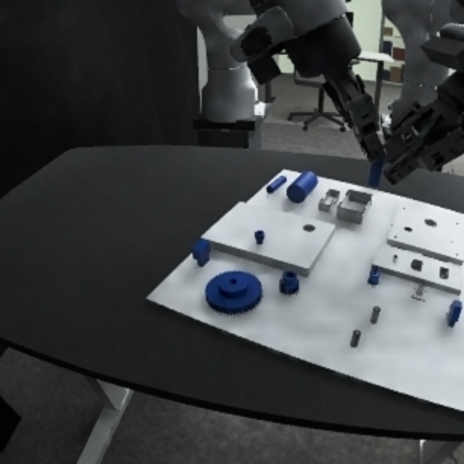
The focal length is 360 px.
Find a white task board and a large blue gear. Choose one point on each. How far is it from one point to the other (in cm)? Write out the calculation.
White task board: pixel (337, 260), depth ≈ 45.0 cm
Large blue gear: pixel (235, 294), depth ≈ 37.6 cm
Difference in the image plane ≈ 12.5 cm
Depth difference = 45.0 − 37.6 = 7.4 cm
Total distance = √(difference in the image plane² + depth difference²) = √(12.5² + 7.4²) = 14.5 cm
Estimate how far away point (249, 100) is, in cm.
85.4
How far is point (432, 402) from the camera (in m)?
0.294
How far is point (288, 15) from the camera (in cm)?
27.5
